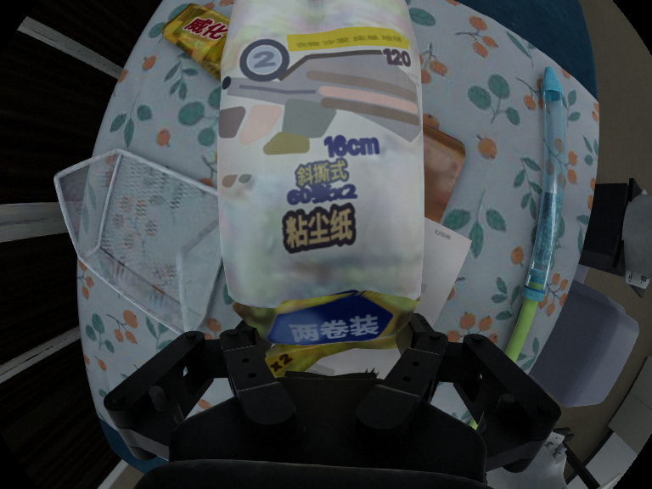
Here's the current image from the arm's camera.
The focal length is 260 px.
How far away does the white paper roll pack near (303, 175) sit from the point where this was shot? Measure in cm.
approximately 9.9 centimetres
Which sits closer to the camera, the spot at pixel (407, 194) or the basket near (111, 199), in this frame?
the spot at pixel (407, 194)
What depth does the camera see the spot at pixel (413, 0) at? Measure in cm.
approximately 21.0 centimetres
